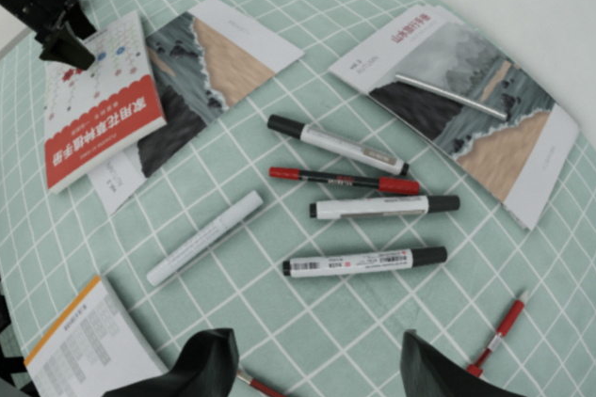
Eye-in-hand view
To line the gripper up with the white marker at (210, 234), it should move 9.7 centimetres to the left and 0.3 centimetres up.
In the gripper's frame, the brochure at (204, 46)'s up/down displacement from the approach line is 20.2 centimetres up.
The TCP, moving up or down in the tool frame to center on the spot at pixel (269, 76), needs to go 15.1 centimetres up.
Relative to where the gripper currently aims, the spot at pixel (130, 205) lies 19.6 centimetres to the left and 2.3 centimetres up.
